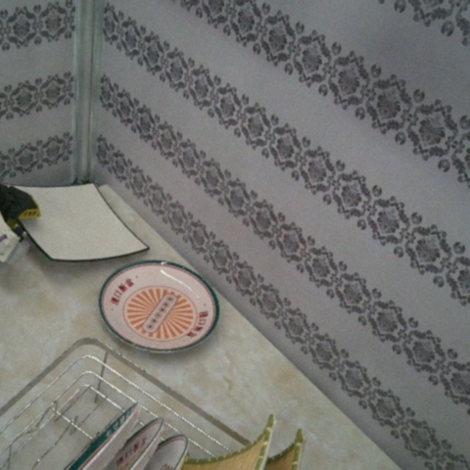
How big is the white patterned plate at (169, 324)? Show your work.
Real size ≈ 20.0 cm
Edges: (98, 306), (219, 306)
Size in the image = 219 − 98 = 121 px
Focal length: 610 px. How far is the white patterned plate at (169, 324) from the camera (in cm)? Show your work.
Depth = focal length × real size ÷ size in the image = 610 × 20.0 ÷ 121 = 100.8 cm
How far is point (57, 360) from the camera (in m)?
0.809
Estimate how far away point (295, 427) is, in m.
0.917
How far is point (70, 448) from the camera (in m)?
0.841
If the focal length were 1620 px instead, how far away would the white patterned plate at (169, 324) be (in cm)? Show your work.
Depth = focal length × real size ÷ size in the image = 1620 × 20.0 ÷ 121 = 267.8 cm
